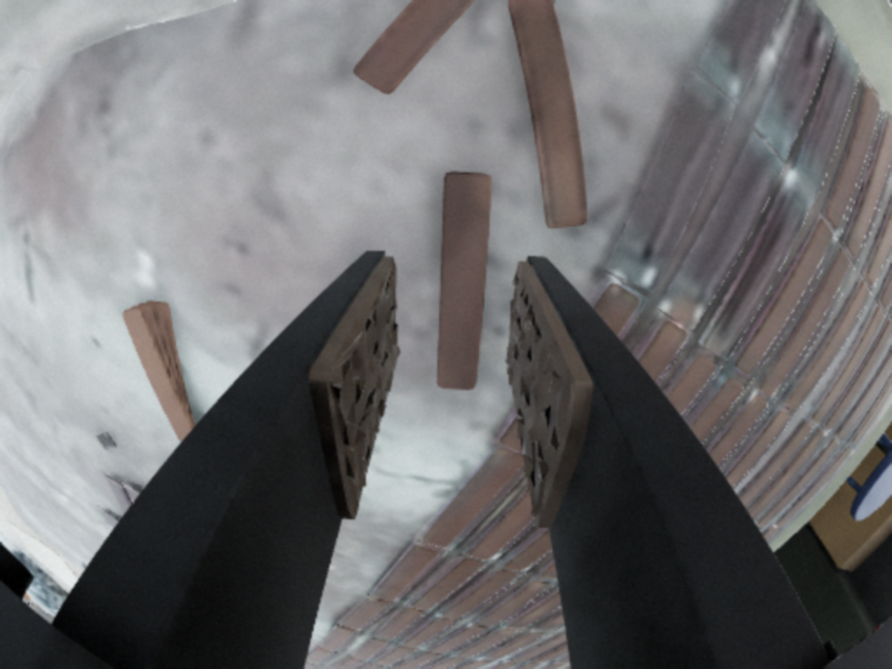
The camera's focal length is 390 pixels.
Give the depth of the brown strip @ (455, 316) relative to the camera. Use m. 0.111
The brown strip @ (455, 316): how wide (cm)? 1.2
